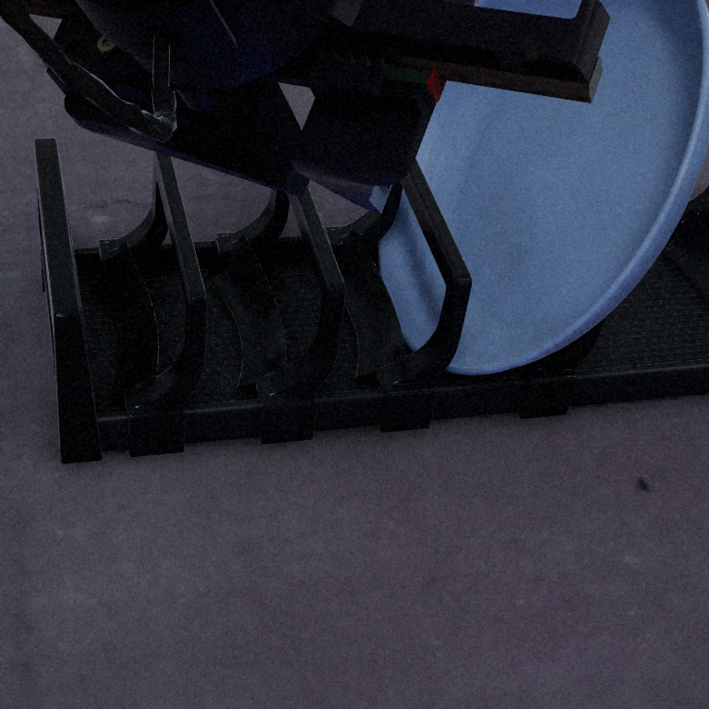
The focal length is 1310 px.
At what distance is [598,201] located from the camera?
0.54 metres

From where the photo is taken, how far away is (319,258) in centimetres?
51.2

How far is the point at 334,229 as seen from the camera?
0.61m

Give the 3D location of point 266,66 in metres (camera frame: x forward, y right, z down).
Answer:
(0.293, -0.020, -0.064)

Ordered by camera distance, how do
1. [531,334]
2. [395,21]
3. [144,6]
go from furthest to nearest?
[531,334] → [395,21] → [144,6]

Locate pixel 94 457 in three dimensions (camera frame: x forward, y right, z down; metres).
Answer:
(0.521, -0.103, 0.041)

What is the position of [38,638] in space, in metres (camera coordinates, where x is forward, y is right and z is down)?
(0.459, -0.111, 0.099)

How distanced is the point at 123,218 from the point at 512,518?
0.25 m

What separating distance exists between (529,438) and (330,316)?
111mm

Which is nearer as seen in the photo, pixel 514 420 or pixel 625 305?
pixel 514 420

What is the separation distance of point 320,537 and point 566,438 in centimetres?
12.3

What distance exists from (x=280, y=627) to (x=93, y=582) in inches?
2.77

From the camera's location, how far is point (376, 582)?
1.620 ft

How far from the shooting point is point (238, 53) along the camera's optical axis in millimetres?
287

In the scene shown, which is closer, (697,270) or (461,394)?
(461,394)

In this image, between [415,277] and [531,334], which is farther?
[415,277]

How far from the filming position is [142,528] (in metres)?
0.50

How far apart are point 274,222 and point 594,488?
0.18m

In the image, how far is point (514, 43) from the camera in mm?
284

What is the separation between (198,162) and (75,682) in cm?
19.5

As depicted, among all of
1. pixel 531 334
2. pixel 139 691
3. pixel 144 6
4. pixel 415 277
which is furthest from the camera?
pixel 415 277

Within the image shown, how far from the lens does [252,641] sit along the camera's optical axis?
46.8 centimetres

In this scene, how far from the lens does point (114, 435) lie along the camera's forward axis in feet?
1.70
